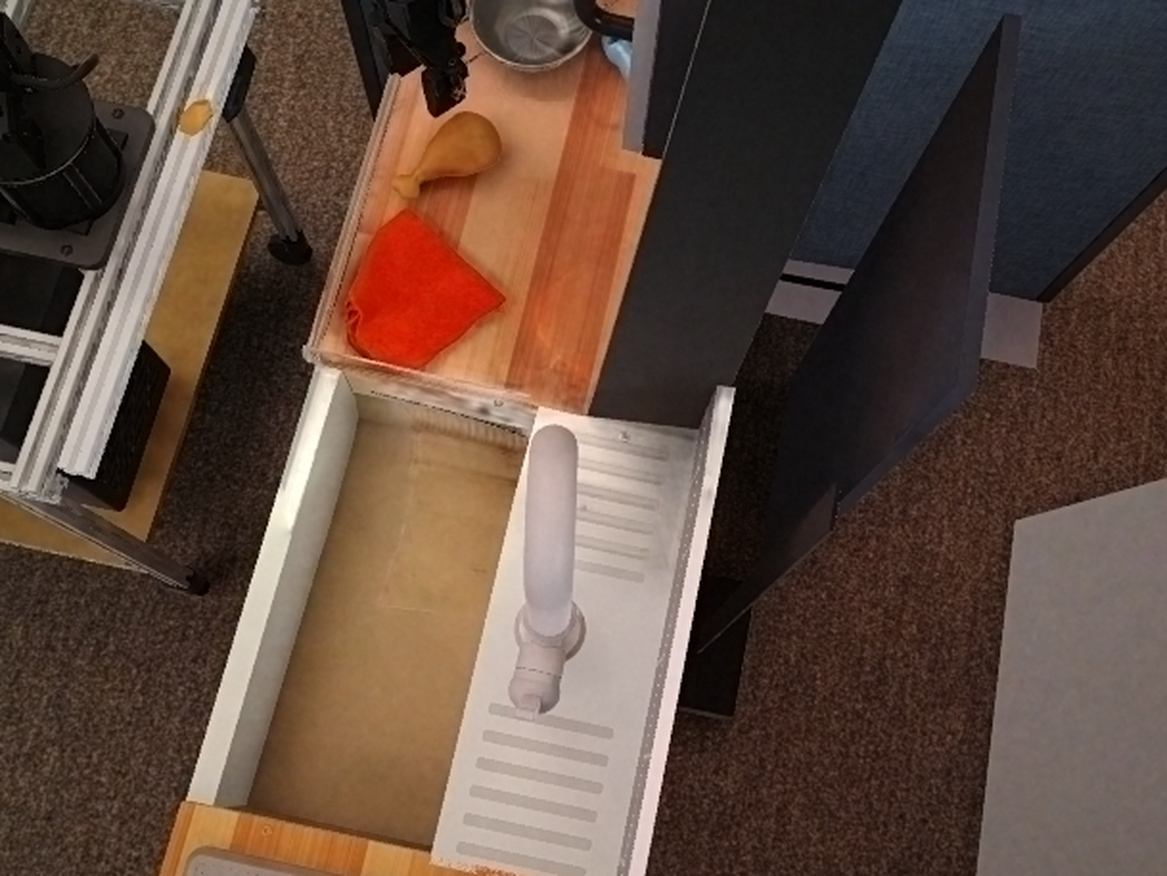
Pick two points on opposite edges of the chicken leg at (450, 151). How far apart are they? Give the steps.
Real span ≈ 8.8 cm
Opposite edges: (391, 181), (496, 128)
Span in pixels = √((496 - 391)² + (181 - 128)²) = 118 px
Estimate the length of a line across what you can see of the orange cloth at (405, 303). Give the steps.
Real span ≈ 10.5 cm
Opposite edges: (359, 354), (454, 251)
Span in pixels = √((454 - 359)² + (354 - 251)²) = 140 px
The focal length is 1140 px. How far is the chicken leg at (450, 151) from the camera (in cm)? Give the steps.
Depth = focal length × real span / span in pixels = 1140 × 8.8 / 118 = 85.0 cm
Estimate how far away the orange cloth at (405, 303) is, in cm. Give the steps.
Depth = focal length × real span / span in pixels = 1140 × 10.5 / 140 = 85.5 cm
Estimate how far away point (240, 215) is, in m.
1.252
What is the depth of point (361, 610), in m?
0.884
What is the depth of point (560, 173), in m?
0.883
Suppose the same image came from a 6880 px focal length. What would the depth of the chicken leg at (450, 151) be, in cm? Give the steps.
Depth = focal length × real span / span in pixels = 6880 × 8.8 / 118 = 513.1 cm
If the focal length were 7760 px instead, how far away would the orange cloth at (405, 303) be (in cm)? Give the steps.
Depth = focal length × real span / span in pixels = 7760 × 10.5 / 140 = 582.0 cm
